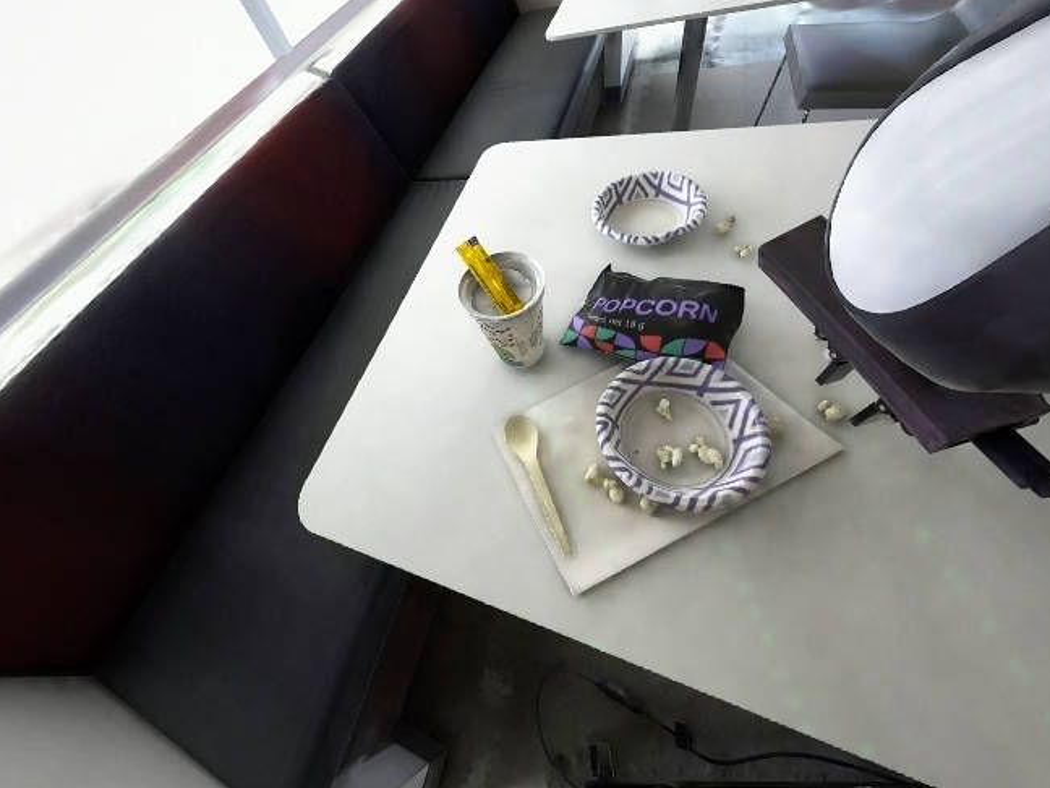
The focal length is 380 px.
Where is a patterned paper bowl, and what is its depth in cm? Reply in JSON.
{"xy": [746, 461], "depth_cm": 34.1}
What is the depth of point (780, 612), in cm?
30.3
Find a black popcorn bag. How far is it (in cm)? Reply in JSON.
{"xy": [708, 307], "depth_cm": 40.3}
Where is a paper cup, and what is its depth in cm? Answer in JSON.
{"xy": [527, 331], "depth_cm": 41.2}
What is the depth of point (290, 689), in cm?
57.4
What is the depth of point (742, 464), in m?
0.342
